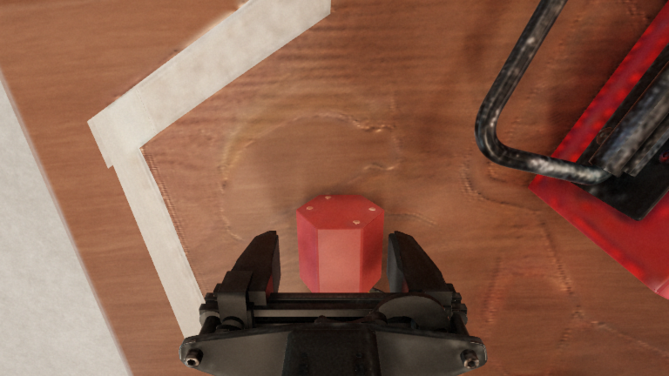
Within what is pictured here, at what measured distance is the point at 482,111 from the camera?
135 mm

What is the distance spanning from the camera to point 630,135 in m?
0.137

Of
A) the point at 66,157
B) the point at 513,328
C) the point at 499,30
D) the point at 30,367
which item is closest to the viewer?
the point at 499,30

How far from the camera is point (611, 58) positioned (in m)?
0.170

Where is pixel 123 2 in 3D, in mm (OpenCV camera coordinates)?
(-92, -81, 164)

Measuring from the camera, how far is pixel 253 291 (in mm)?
139

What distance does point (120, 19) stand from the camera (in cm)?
16.7

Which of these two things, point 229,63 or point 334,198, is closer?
point 229,63

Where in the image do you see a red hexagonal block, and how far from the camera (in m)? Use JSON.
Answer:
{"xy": [334, 264], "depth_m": 0.173}

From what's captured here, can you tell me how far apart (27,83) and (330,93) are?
14.4 centimetres

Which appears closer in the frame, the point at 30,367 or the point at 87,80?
the point at 87,80

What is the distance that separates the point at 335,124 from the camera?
0.184 metres

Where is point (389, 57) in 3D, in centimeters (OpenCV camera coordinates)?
(2.5, -6.0, 17.1)

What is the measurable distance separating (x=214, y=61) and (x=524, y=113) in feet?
0.487

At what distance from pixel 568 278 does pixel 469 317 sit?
0.060m

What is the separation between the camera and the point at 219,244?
0.213 metres

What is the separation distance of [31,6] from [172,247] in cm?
13.0

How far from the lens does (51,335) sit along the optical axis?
1136 millimetres
